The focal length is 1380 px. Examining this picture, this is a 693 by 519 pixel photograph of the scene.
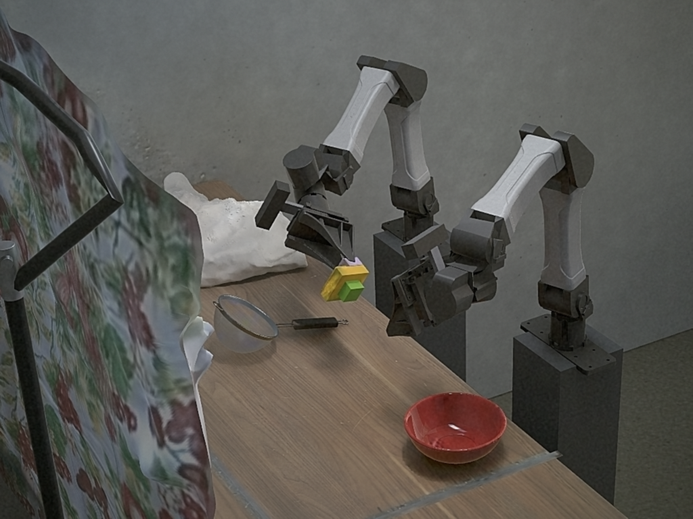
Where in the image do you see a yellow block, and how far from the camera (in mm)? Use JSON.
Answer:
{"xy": [347, 284], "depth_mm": 2355}

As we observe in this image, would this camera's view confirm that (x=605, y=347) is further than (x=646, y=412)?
No

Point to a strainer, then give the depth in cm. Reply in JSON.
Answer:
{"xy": [254, 326], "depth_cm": 254.6}

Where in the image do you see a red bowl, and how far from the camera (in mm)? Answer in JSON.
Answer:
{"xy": [466, 424], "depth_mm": 2257}

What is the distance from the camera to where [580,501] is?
208.8 centimetres

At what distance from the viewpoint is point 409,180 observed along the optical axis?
108.64 inches

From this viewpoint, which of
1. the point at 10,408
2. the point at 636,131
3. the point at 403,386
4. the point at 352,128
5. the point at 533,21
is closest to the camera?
the point at 10,408

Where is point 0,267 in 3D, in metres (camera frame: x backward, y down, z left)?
(-1.308, 0.007, 0.328)

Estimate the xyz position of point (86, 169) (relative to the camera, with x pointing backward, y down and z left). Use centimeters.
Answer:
(-139.5, -9.1, 26.3)

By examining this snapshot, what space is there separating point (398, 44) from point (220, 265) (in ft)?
2.797

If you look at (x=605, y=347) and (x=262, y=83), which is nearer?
(x=605, y=347)

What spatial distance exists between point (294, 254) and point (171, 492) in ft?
4.361

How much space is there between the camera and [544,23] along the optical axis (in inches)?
135.82

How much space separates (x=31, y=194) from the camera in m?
1.703

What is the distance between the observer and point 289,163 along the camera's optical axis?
2.441 metres

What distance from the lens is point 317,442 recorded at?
88.66 inches

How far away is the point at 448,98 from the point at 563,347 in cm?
110.0

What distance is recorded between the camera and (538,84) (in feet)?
11.538

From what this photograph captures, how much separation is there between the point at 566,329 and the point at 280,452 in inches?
22.62

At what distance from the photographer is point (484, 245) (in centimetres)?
210.0
